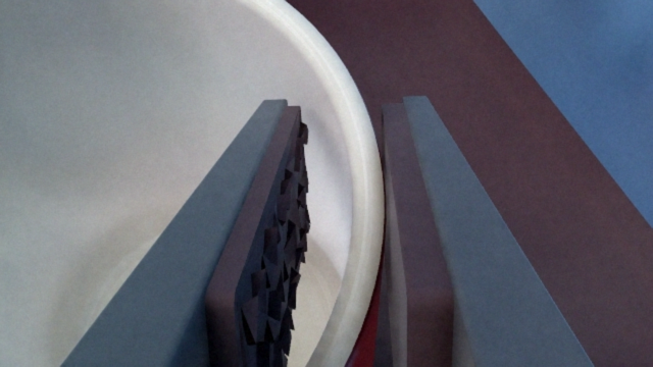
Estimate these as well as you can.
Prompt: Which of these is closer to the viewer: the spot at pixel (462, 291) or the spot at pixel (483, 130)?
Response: spot at pixel (462, 291)

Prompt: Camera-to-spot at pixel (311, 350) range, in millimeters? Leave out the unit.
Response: 155

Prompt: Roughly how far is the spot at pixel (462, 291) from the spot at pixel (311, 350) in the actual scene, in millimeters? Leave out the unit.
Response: 118

